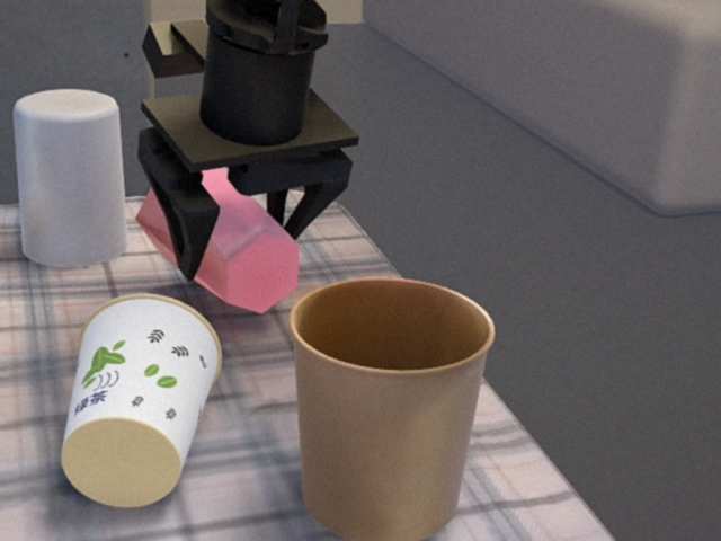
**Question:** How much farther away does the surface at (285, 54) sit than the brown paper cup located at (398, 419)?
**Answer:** 9.4cm.

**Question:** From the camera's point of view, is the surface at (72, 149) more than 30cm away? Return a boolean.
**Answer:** True

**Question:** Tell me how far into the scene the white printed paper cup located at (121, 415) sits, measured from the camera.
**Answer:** 46.5cm.

